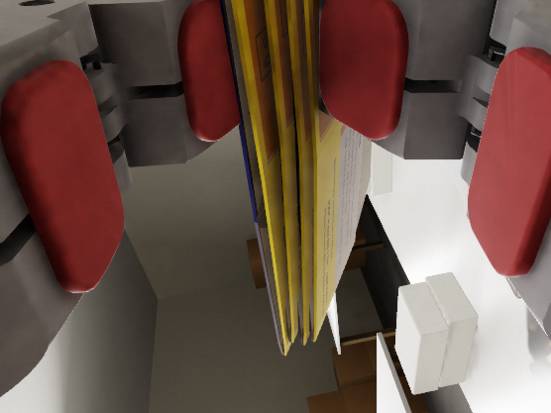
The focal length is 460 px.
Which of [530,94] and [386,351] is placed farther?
[386,351]

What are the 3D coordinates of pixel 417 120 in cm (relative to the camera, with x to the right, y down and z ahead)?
(3.1, -1.9, 10.0)

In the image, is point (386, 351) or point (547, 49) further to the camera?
point (386, 351)

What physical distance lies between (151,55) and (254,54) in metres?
0.03

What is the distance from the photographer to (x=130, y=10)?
0.294 feet

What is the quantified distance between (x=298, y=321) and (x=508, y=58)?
0.14 metres

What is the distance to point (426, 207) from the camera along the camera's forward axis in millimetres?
1004

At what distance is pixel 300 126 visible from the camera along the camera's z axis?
13.1 centimetres

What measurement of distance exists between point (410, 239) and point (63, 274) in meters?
1.17

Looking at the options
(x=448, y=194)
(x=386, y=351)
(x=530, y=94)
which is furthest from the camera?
(x=386, y=351)

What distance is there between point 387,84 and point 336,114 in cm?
2.3

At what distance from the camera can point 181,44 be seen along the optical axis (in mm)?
95

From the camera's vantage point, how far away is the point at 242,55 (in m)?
0.11

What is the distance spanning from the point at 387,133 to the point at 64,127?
69mm

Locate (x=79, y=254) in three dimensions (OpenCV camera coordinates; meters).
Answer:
(-0.027, 0.007, 0.065)

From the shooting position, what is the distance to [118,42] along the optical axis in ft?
0.30

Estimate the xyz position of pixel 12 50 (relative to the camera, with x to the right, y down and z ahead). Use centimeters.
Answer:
(-3.2, -1.9, 5.8)

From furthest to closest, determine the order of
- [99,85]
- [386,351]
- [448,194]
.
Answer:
[386,351] > [448,194] > [99,85]

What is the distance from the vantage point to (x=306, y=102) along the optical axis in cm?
13.3

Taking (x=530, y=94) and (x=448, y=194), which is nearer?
(x=530, y=94)

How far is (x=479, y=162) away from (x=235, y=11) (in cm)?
6.1

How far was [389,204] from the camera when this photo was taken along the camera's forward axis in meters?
1.31

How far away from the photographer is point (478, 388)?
89.5 centimetres
